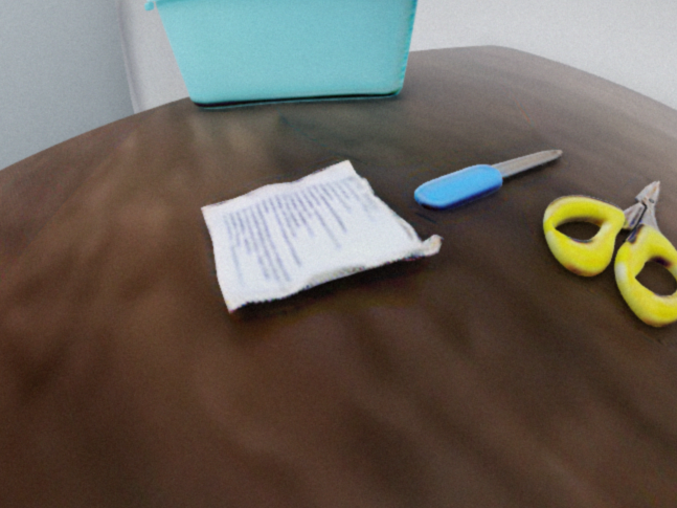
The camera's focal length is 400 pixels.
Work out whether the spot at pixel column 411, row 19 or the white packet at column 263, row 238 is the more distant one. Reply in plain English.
The farther one is the spot at pixel column 411, row 19.

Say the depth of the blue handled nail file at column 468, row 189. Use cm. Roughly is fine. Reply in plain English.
That's 12 cm.

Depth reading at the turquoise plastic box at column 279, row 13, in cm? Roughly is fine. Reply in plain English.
It's about 15 cm away.

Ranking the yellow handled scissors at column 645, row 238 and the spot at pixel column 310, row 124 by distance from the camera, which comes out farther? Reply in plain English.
The spot at pixel column 310, row 124, I'd say.

